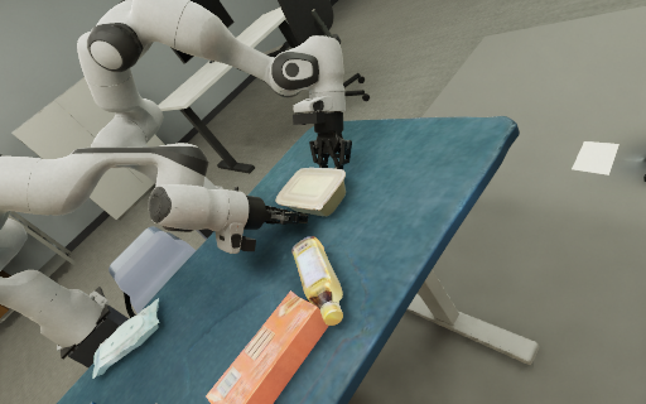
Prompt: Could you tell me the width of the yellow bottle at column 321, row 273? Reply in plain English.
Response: Somewhere near 62mm.

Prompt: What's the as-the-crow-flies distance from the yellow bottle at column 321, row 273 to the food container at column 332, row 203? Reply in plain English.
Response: ~239mm

